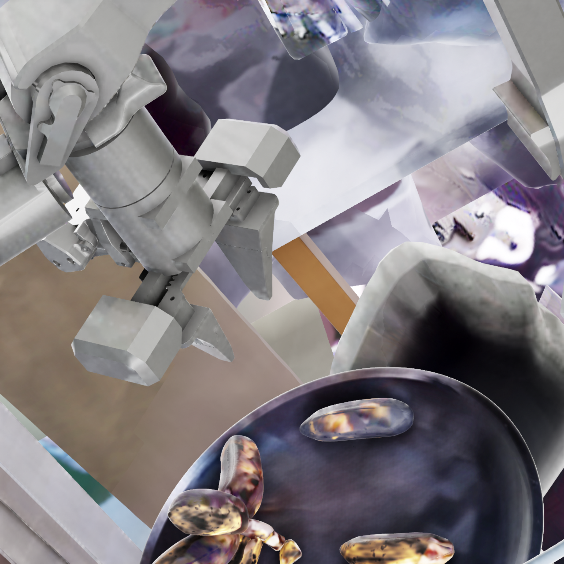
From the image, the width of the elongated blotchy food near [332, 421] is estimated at 0.03 metres.
